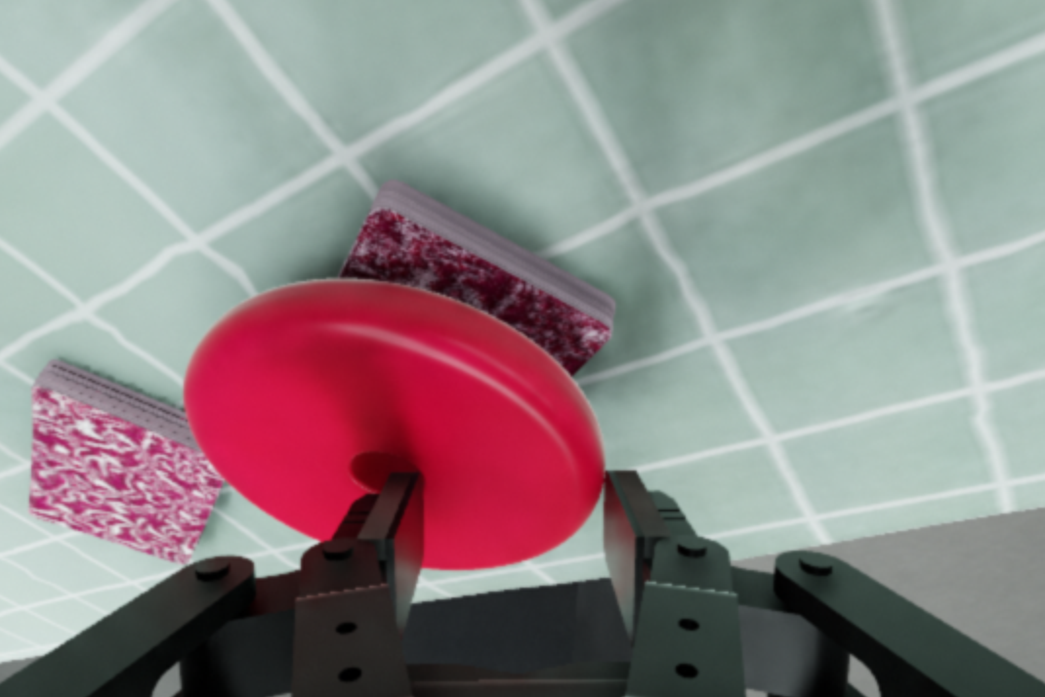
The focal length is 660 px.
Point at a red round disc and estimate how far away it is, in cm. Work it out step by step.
Position in the image: (454, 414)
Endpoints: (185, 369), (605, 473)
Apparent size = √((605 − 185)² + (473 − 369)²) = 433 px
True size ≈ 9.1 cm
Depth = focal length × true size ÷ apparent size = 660 × 9.1 ÷ 433 = 13.9 cm
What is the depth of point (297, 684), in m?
0.071
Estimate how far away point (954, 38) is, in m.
0.105
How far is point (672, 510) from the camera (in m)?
0.139
